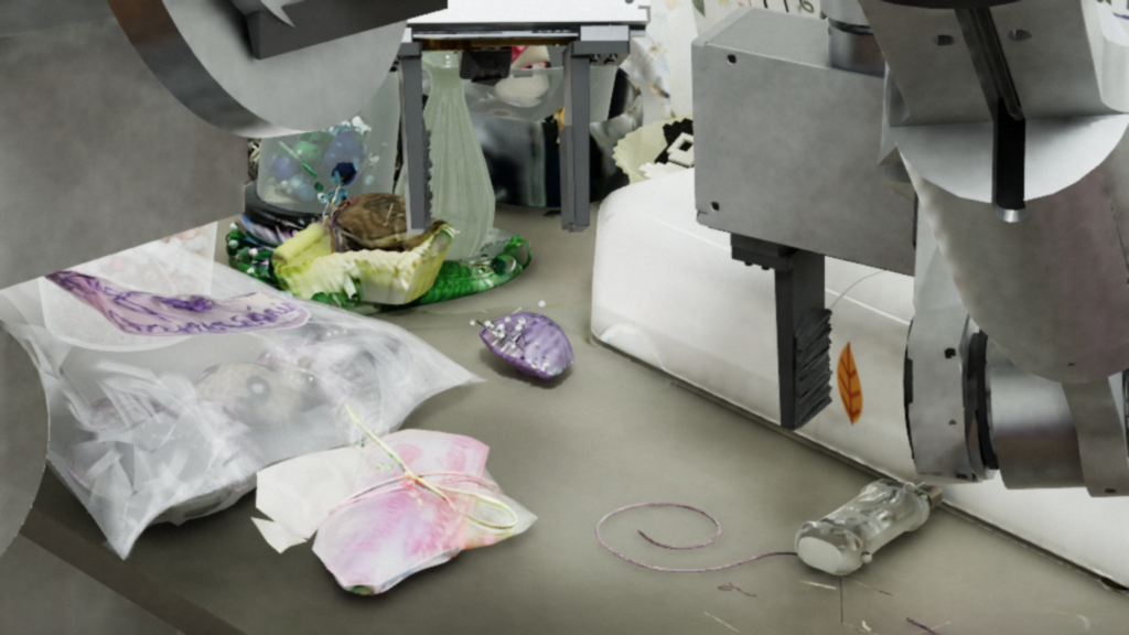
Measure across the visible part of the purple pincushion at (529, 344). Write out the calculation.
Physical size: about 3.7 cm
Edge pixels: (496, 354), (565, 334)
Size in pixels = sqrt((565 - 496)^2 + (354 - 334)^2) = 72 px
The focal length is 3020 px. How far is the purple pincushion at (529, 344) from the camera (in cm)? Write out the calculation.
Depth = focal length * physical size / size in pixels = 3020 * 3.7 / 72 = 155.2 cm
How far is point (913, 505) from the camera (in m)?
1.358
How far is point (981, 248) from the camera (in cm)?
81.1
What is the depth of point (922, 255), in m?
1.004
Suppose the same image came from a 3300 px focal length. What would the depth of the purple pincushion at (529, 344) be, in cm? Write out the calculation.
Depth = focal length * physical size / size in pixels = 3300 * 3.7 / 72 = 169.6 cm
